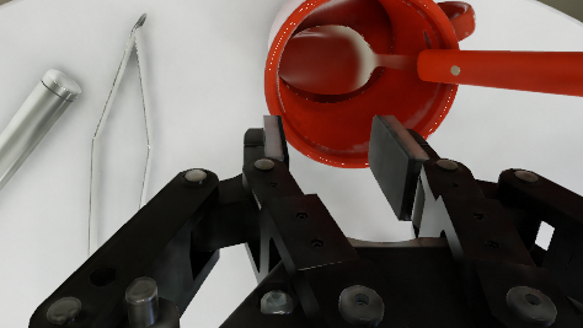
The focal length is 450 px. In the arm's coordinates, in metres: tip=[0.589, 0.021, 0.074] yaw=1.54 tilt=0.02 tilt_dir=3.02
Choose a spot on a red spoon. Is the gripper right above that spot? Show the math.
Red spoon: at (330, 59)
Spot straight below the gripper: (290, 59)
Error right in the picture ≈ 0.023 m
Error up in the picture ≈ 0.003 m
Picture right, in the arm's axes = (cos(yaw), sin(yaw)) = (cos(1.54), sin(1.54)) = (0.031, 1.000)
Picture up, in the arm's axes = (-sin(yaw), cos(yaw)) = (-1.000, 0.031)
Move = error right × picture right + error up × picture up = 0.023 × (0.031, 1.000) + 0.003 × (-1.000, 0.031) = (-0.002, 0.023) m
Target = tip + move = (0.589, 0.021) + (-0.002, 0.023) = (0.587, 0.044) m
Length of the move = √((-0.002)² + 0.023²) = 0.023 m
Lined up (within 0.02 m)? 0.023 ≥ 0.02, so no
